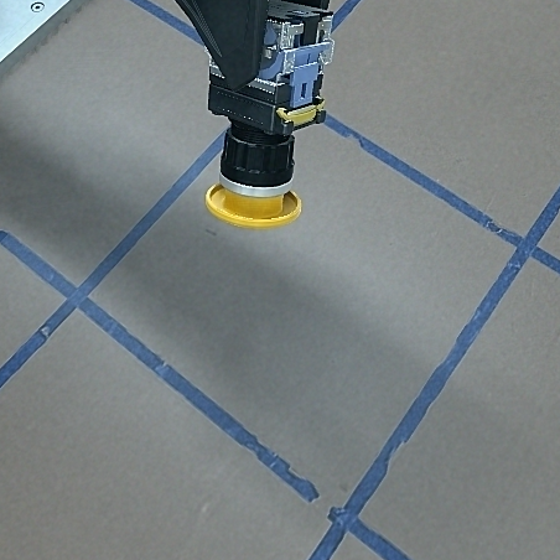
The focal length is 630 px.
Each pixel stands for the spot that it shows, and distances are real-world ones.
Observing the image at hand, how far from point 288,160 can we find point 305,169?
272 millimetres

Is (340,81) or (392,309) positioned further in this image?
(340,81)

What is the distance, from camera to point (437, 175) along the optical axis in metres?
0.51

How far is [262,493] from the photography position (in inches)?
16.53

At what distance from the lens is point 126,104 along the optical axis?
0.52 m

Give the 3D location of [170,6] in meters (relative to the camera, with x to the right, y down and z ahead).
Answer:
(-0.100, -0.249, 0.553)

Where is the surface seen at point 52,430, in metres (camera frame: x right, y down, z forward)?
(-0.155, 0.102, 0.424)

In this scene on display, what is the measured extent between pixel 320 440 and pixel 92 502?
0.15 m

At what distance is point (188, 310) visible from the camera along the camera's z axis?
45.8 cm

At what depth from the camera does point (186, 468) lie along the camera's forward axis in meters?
0.42

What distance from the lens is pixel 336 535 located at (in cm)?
41.4

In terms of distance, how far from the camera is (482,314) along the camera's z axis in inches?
18.50

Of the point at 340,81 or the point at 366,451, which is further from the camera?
the point at 340,81

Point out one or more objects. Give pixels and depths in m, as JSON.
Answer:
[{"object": "yellow button", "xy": [306, 42], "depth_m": 0.206}]

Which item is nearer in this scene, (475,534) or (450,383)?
(475,534)

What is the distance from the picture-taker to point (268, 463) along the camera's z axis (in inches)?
16.78

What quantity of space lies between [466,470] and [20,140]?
0.42 metres

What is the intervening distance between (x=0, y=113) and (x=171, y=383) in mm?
273
